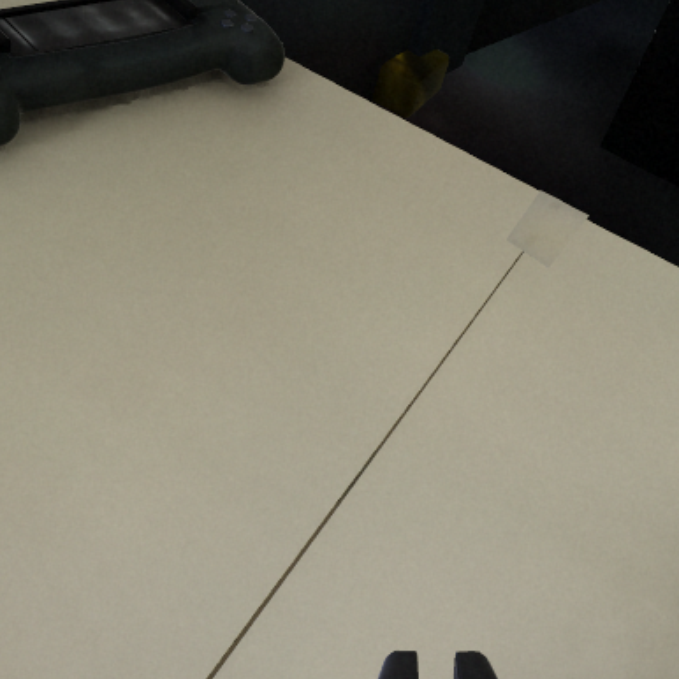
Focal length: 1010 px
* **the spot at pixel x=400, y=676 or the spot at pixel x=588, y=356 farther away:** the spot at pixel x=588, y=356
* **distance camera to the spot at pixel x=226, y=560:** 0.39 meters
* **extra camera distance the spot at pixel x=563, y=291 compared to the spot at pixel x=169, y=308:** 0.08 meters
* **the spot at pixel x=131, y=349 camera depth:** 0.46 meters
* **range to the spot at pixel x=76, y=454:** 0.42 meters
